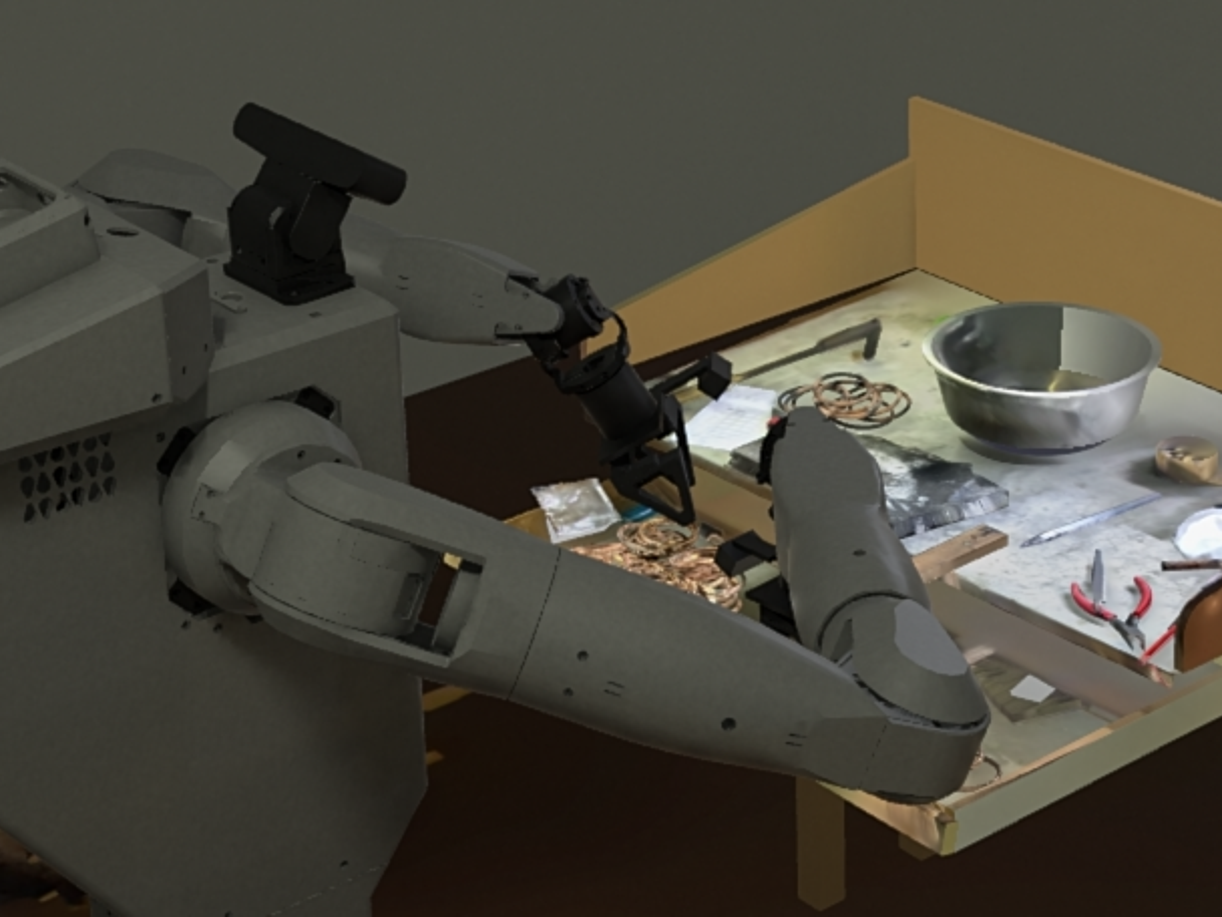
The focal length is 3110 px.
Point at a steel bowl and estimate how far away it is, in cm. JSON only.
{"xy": [1056, 387], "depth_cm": 319.0}
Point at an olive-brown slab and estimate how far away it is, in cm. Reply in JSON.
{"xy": [999, 684], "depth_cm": 280.0}
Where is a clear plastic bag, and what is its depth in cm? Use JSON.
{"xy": [575, 499], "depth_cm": 309.9}
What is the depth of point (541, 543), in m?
2.202
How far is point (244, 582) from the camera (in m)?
2.234
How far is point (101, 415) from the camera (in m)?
2.131
